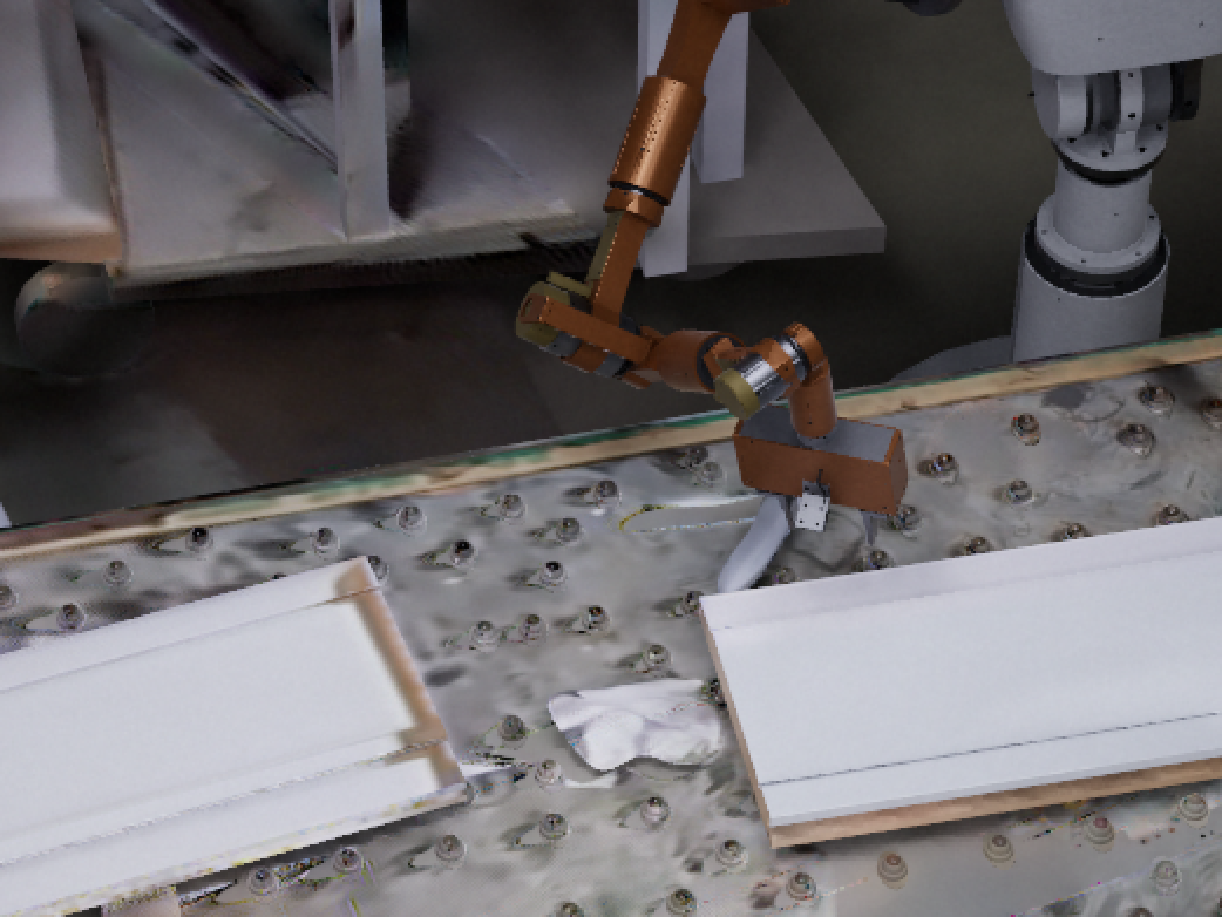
how long is the crumpled white cloth @ 599,728 actually, not in the image
(1) 0.5 feet
(2) 0.9 feet
(3) 0.3 feet
(1)
Compute the depth of the long white board @ 1094,711 in camera coordinates.
(1) 13.9 feet
(2) 20.4 feet
(1)
